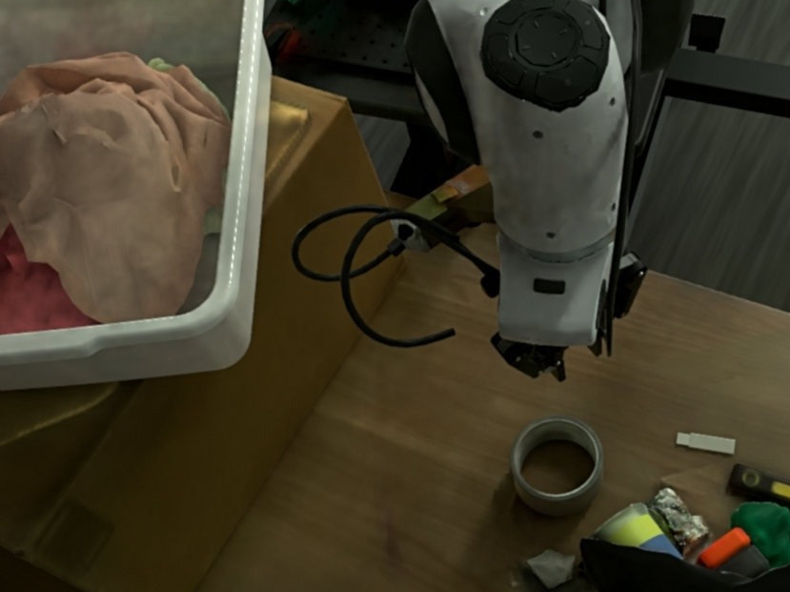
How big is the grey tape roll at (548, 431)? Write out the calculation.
Actual size: about 9.7 cm
Edge pixels: (556, 415), (556, 516)
Apparent size = 516 - 415 = 101 px
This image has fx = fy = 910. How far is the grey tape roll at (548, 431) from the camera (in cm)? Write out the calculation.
Depth = focal length * actual size / apparent size = 910 * 9.7 / 101 = 87.4 cm
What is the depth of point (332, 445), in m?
0.946
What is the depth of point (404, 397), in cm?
96.0
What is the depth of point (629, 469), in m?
0.898
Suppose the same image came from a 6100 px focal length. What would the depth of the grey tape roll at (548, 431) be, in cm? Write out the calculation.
Depth = focal length * actual size / apparent size = 6100 * 9.7 / 101 = 585.8 cm
